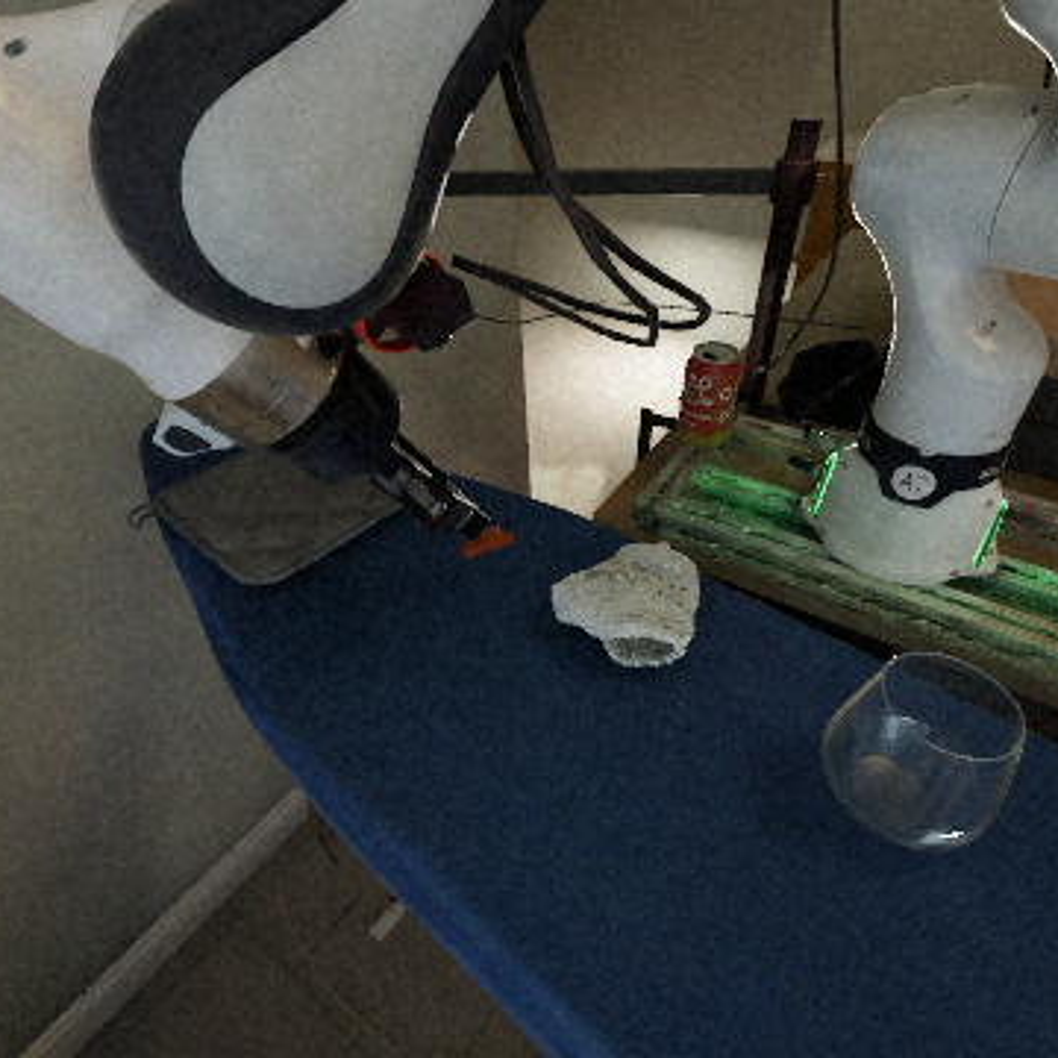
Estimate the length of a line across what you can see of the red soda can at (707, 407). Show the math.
Actual size ≈ 12.8 cm
Edge pixels: (701, 449), (717, 341)
Apparent size = sqrt((717 - 701)^2 + (449 - 341)^2) = 109 px
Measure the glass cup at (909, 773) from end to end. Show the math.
Actual size ≈ 11.1 cm
Edge pixels: (878, 837), (966, 661)
Apparent size = sqrt((966 - 878)^2 + (837 - 661)^2) = 197 px
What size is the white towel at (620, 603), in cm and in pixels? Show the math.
Actual size ≈ 11.6 cm
Edge pixels: (553, 603), (699, 603)
Apparent size = 699 - 553 = 146 px
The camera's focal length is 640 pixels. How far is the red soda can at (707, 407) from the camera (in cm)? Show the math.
Depth = focal length * actual size / apparent size = 640 * 12.8 / 109 = 75.2 cm
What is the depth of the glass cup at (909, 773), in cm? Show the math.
Depth = focal length * actual size / apparent size = 640 * 11.1 / 197 = 36.1 cm
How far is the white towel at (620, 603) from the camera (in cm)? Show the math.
Depth = focal length * actual size / apparent size = 640 * 11.6 / 146 = 50.8 cm
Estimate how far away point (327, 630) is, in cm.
52.5
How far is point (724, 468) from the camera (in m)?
0.78
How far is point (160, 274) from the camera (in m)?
0.20
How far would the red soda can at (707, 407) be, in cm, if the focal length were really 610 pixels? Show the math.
Depth = focal length * actual size / apparent size = 610 * 12.8 / 109 = 71.6 cm
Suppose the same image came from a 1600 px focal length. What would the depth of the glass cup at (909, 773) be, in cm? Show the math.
Depth = focal length * actual size / apparent size = 1600 * 11.1 / 197 = 90.2 cm
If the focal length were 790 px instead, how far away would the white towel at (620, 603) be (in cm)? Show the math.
Depth = focal length * actual size / apparent size = 790 * 11.6 / 146 = 62.8 cm
